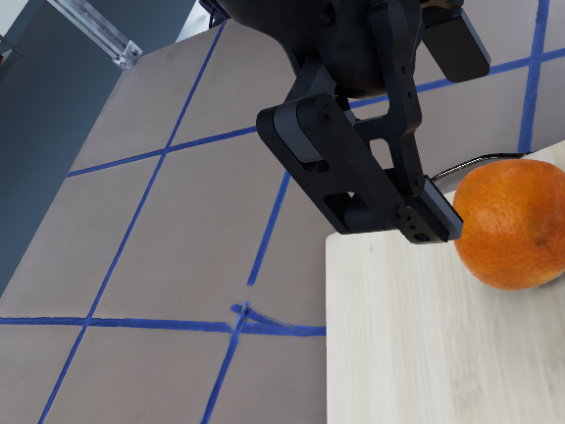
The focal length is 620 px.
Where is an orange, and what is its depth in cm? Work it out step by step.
Position in the image: (525, 222)
Endpoints: (515, 159), (519, 290)
Size in the image = √((519 − 515)² + (290 − 159)²) = 131 px
True size ≈ 7.6 cm
Depth = focal length × true size / size in the image = 620 × 7.6 / 131 = 36.0 cm
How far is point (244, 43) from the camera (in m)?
0.83
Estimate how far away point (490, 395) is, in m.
0.36
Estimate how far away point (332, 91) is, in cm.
20.1
